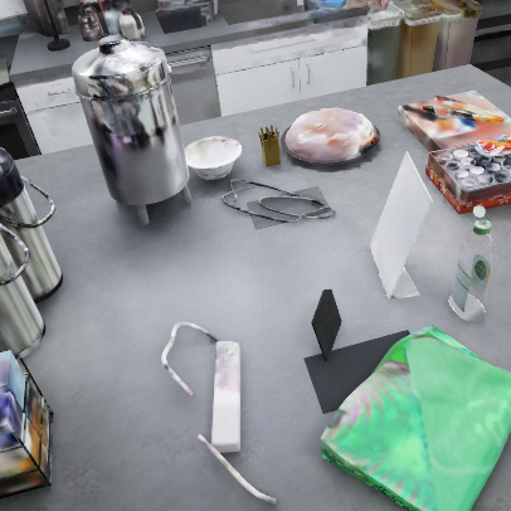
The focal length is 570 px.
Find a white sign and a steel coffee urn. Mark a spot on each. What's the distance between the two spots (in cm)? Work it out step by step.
White sign: at (392, 258), depth: about 123.9 cm
Steel coffee urn: at (134, 102), depth: about 131.2 cm
Gap in the image plane: about 67.4 cm
Depth gap = 131.2 - 123.9 = 7.3 cm
Straight-line distance = sqrt(gap in the image plane^2 + depth gap^2) = sqrt(67.4^2 + 7.3^2) = 67.8 cm
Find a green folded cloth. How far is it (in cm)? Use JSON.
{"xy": [446, 452], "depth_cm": 93.0}
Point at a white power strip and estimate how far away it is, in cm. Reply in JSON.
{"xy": [227, 413], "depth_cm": 103.0}
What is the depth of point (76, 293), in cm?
135.8
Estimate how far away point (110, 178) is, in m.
1.467
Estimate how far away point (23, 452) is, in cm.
92.3
